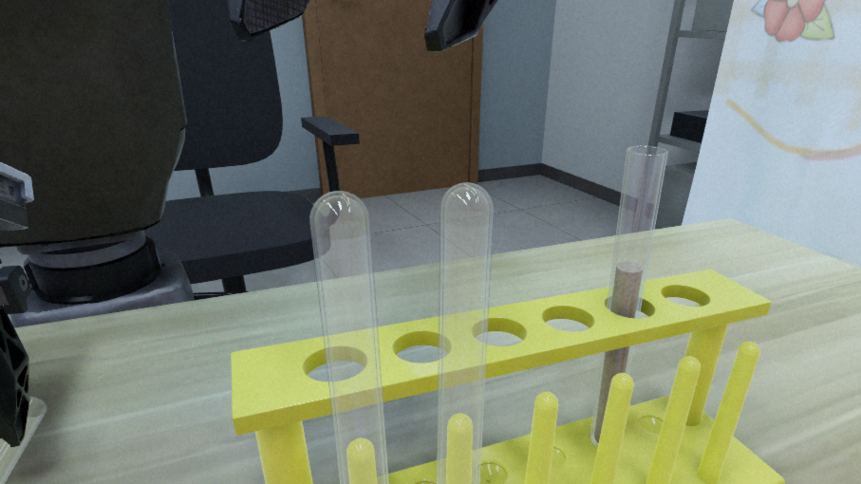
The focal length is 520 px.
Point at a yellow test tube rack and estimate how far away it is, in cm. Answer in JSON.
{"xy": [640, 461], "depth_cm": 25.5}
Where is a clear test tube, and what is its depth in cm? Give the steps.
Location: (463, 373)
Opposite edges: (437, 384), (484, 385)
Size in the image = sqrt((484 - 437)^2 + (385 - 384)^2) = 47 px
Physical size: about 1.4 cm
Distance = focal length * physical size / size in the image = 520 * 1.4 / 47 = 15.5 cm
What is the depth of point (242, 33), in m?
0.127
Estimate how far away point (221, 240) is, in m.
1.196
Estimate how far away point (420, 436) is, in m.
0.286
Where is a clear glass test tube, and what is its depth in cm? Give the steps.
Location: (635, 206)
Opposite edges: (619, 315), (648, 146)
Size in the image = sqrt((648 - 619)^2 + (315 - 146)^2) = 171 px
Physical size: about 6.9 cm
Distance = focal length * physical size / size in the image = 520 * 6.9 / 171 = 21.0 cm
